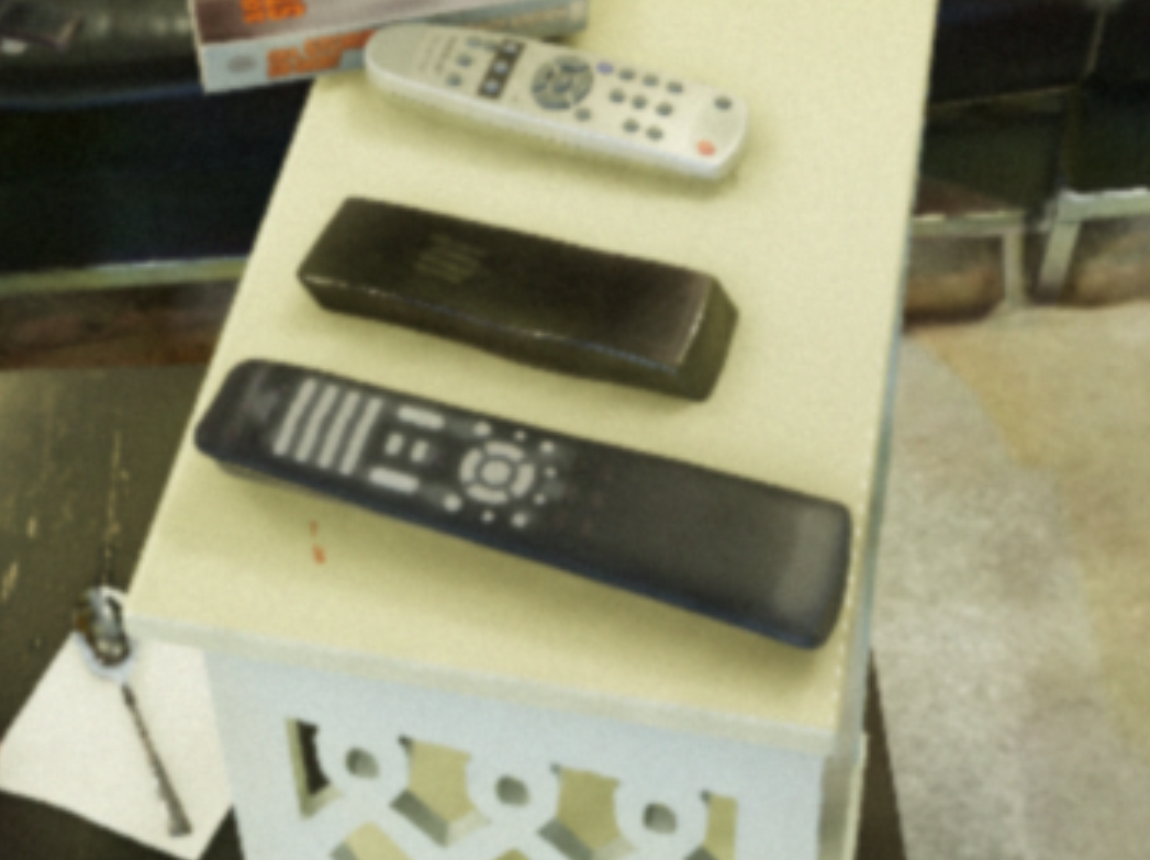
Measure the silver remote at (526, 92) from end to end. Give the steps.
Real span ~ 16.5 cm
Endpoints: (365, 59), (750, 139)
Apparent span = sqrt((750 - 365)**2 + (139 - 59)**2) = 393 px
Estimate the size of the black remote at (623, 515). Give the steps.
Real span ~ 23.9 cm
Endpoints: (217, 392), (846, 583)
Apparent span = sqrt((846 - 217)**2 + (583 - 392)**2) = 657 px
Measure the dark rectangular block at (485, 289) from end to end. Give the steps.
Real span ~ 17.1 cm
Endpoints: (307, 250), (731, 344)
Apparent span = sqrt((731 - 307)**2 + (344 - 250)**2) = 434 px
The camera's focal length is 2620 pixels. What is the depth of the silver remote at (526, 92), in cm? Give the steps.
Distance = focal length * real span / apparent span = 2620 * 16.5 / 393 = 110.0 cm
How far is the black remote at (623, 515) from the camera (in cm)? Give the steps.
Distance = focal length * real span / apparent span = 2620 * 23.9 / 657 = 95.3 cm
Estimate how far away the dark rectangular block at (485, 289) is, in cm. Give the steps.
Distance = focal length * real span / apparent span = 2620 * 17.1 / 434 = 103.2 cm
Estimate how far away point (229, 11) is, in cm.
114.4
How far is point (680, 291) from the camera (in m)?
1.014
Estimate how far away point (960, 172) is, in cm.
236.1
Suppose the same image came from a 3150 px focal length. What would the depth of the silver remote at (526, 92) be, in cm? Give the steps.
Distance = focal length * real span / apparent span = 3150 * 16.5 / 393 = 132.3 cm
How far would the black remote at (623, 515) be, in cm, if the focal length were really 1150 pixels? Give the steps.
Distance = focal length * real span / apparent span = 1150 * 23.9 / 657 = 41.8 cm
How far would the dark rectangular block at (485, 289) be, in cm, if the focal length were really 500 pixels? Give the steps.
Distance = focal length * real span / apparent span = 500 * 17.1 / 434 = 19.7 cm
